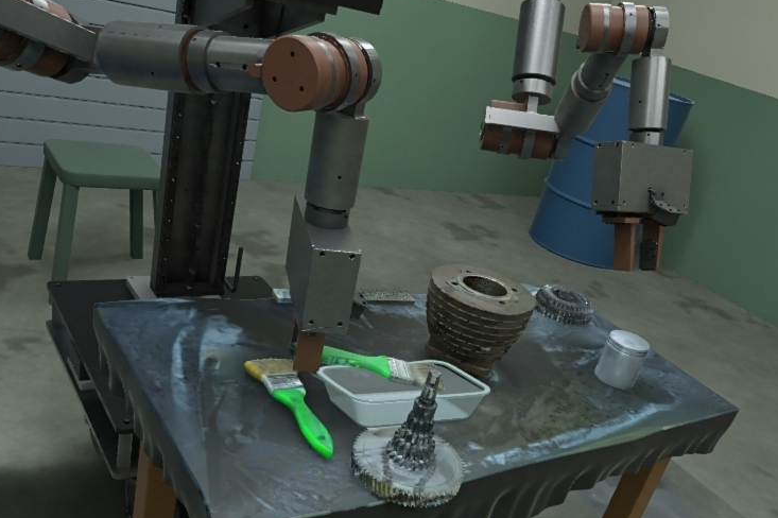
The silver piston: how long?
7.8 centimetres
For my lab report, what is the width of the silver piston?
5.5 centimetres
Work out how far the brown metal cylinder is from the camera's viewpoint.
84.6 centimetres
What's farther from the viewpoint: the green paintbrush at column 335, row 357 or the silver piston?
the silver piston
